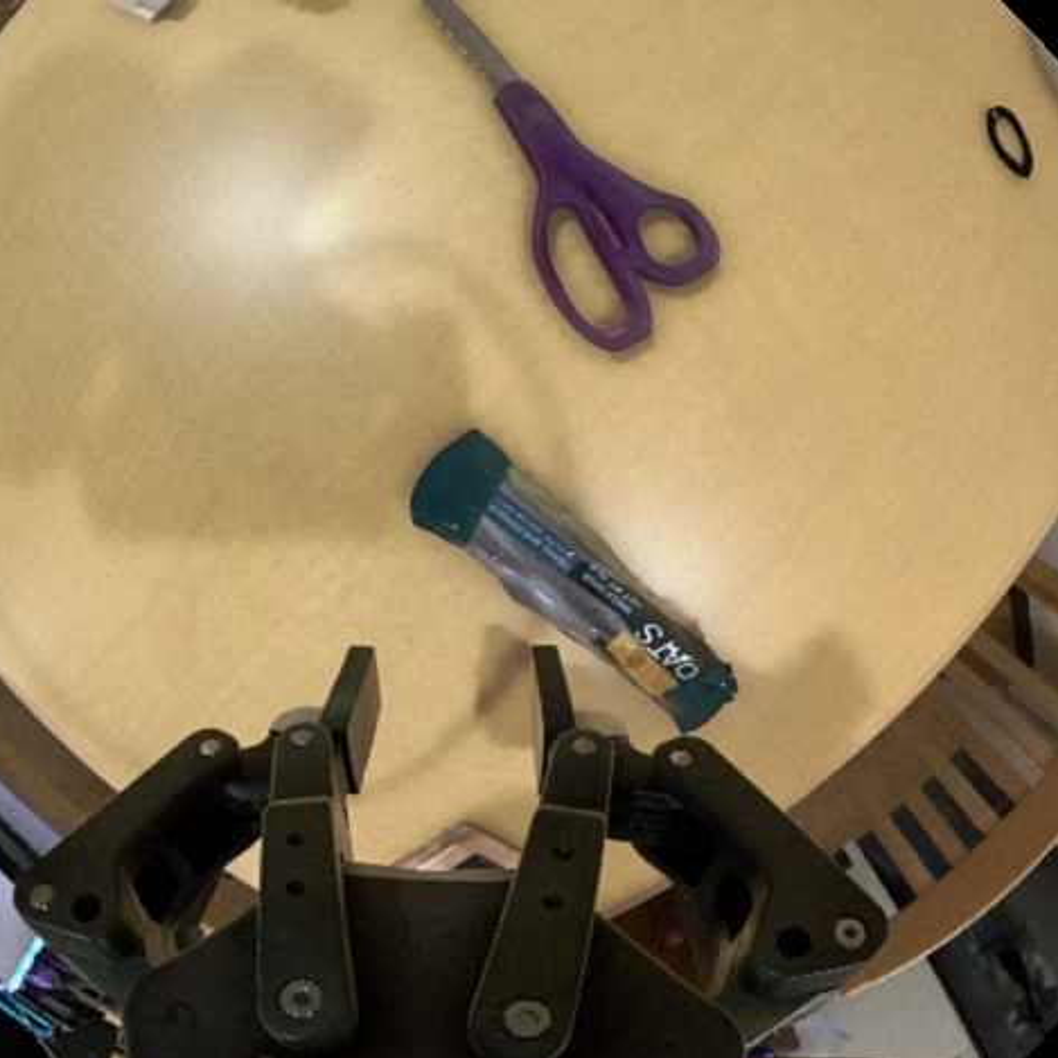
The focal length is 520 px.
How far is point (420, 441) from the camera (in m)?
0.195
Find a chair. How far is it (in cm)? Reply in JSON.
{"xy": [921, 926], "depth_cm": 26.2}
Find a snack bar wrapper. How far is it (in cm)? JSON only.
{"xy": [693, 684], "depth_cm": 20.2}
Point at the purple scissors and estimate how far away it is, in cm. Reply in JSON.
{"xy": [529, 127], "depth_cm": 14.7}
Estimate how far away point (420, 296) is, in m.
0.177
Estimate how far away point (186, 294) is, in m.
0.172
